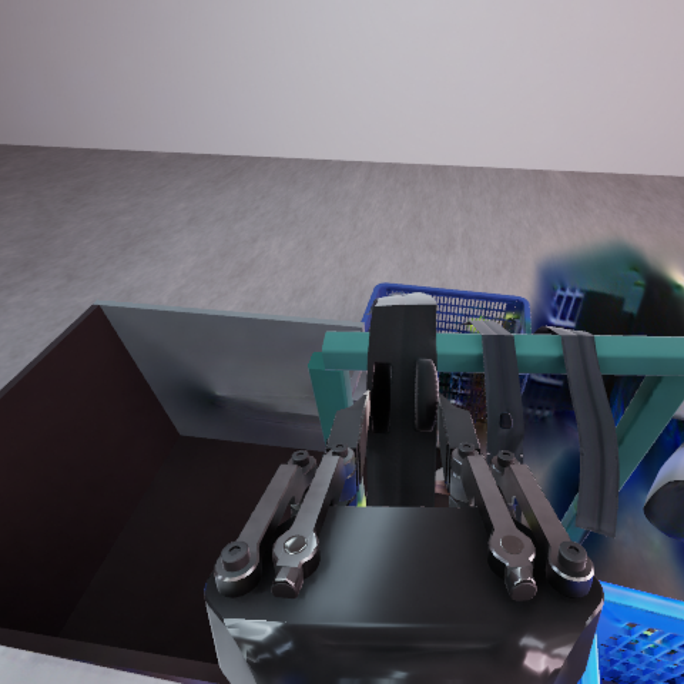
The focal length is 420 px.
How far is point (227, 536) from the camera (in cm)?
104.0
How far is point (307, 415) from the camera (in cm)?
110.2
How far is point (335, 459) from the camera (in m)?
0.132
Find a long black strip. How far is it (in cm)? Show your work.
Pixel: (596, 431)
Edges: (562, 326), (609, 536)
Span in the image = √((609 - 562)² + (536 - 326)²) = 215 px
True span ≈ 19.0 cm
Distance = focal length · true span / span in the image = 420 · 19.0 / 215 = 37.1 cm
